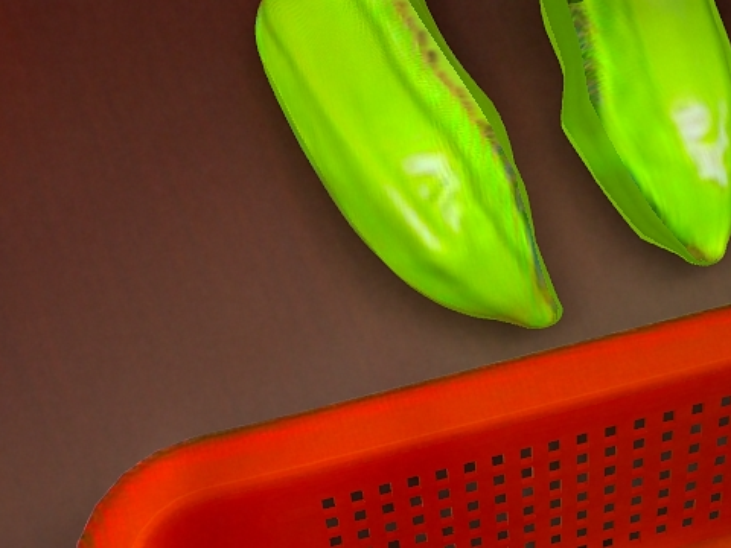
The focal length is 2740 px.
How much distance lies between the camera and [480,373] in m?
0.69

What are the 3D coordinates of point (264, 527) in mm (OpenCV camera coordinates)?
(-26, 65, 701)

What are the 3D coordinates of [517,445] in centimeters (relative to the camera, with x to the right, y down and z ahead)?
(3.8, 4.3, 69.6)

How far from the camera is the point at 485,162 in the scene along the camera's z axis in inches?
30.37

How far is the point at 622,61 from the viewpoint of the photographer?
77.7cm

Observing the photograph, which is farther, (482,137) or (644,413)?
(482,137)

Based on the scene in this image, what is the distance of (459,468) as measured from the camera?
2.292ft

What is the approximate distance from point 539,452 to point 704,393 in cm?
4.5

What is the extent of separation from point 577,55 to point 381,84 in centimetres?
5.9

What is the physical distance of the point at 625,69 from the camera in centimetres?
77.6

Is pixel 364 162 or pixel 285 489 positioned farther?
pixel 364 162

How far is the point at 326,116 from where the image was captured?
779mm

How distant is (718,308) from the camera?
693mm

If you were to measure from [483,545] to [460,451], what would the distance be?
5.9 cm

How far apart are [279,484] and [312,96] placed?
0.470 ft

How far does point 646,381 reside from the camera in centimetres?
68.7
